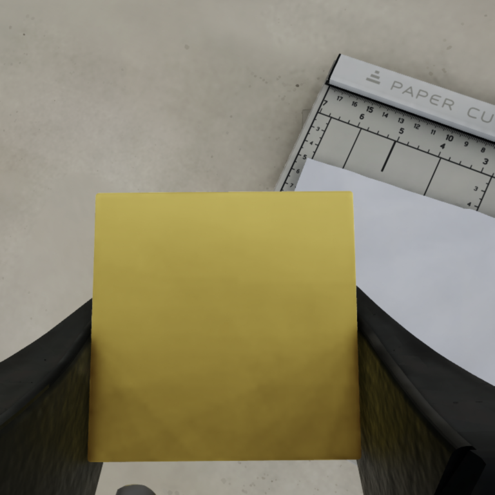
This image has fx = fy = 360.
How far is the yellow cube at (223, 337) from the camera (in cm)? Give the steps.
Physical span ≈ 6.0 cm
Edges: (222, 192), (224, 460)
Apparent span = √((224 - 222)² + (460 - 192)²) = 268 px
Depth = focal length × physical span / apparent span = 360 × 6.0 / 268 = 8.1 cm
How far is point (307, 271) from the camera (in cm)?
8.2
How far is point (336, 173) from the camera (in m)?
0.218
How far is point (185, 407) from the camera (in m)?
0.079
